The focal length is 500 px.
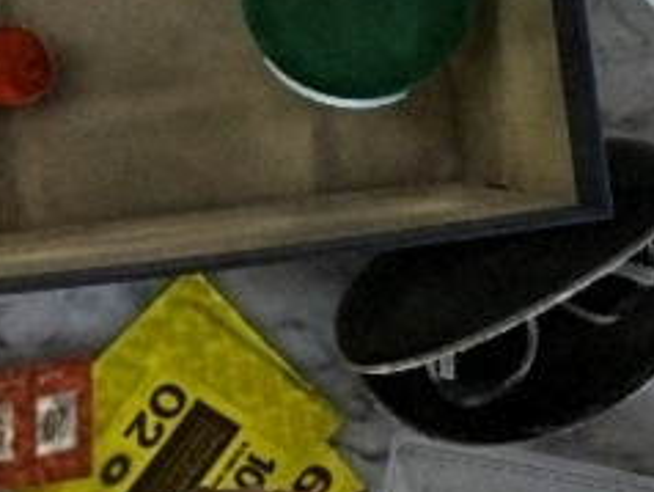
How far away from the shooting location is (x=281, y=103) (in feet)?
0.811

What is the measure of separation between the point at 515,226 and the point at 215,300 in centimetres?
16.4

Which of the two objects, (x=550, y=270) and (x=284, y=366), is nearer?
(x=550, y=270)

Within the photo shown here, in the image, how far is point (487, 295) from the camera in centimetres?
19.0

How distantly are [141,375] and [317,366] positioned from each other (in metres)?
0.092

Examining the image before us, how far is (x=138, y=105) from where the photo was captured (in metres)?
0.243

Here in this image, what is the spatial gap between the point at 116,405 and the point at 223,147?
0.482 ft

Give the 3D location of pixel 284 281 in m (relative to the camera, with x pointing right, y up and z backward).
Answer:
(-0.025, -0.016, -0.270)

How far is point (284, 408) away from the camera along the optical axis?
28.0cm

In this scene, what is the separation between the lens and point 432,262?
200 mm

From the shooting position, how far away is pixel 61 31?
23.2 centimetres

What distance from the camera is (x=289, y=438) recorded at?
28.3 cm

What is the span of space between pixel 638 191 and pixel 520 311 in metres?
0.061

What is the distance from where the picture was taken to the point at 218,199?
10.09 inches

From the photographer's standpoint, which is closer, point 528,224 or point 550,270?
point 528,224

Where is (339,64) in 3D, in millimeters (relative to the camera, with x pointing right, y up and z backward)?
(4, 70, -182)

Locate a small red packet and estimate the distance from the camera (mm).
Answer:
[12,446], 272 mm

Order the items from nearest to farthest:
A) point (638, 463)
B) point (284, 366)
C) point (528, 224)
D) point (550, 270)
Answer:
1. point (528, 224)
2. point (550, 270)
3. point (284, 366)
4. point (638, 463)
